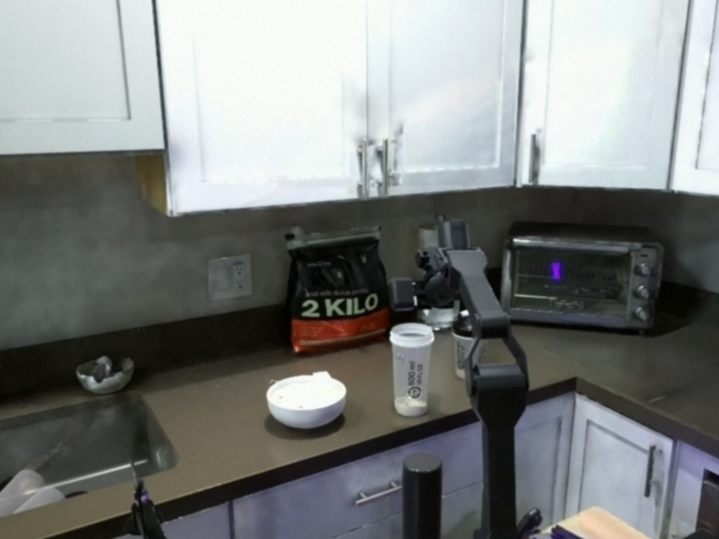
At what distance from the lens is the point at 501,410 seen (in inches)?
34.98

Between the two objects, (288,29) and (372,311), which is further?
(372,311)

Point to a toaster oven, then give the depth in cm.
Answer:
[562, 279], 187.1 cm

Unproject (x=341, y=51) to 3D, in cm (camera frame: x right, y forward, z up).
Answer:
(-3.9, 143.6, 48.3)

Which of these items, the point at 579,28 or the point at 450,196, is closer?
the point at 579,28

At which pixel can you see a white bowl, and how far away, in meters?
(297,416), 1.288 meters

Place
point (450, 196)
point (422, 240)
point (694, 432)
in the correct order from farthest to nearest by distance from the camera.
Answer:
point (450, 196), point (422, 240), point (694, 432)

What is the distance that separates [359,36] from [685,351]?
1.195 meters

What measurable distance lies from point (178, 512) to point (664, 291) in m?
1.630

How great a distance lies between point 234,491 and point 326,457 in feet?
0.610

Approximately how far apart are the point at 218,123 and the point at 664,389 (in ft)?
3.866

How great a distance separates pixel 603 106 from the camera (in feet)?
5.451

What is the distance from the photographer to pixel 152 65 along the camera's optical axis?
124.6 centimetres

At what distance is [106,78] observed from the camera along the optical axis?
1217 mm

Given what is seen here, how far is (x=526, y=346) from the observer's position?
1788mm

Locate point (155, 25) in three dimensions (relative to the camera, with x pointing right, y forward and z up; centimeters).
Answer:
(-38.8, 125.2, 46.5)

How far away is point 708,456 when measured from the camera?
4.352 feet

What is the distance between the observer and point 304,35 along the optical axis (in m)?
1.387

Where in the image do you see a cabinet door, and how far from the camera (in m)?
[243, 100], 1.352 m

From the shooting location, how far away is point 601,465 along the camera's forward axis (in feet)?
5.154
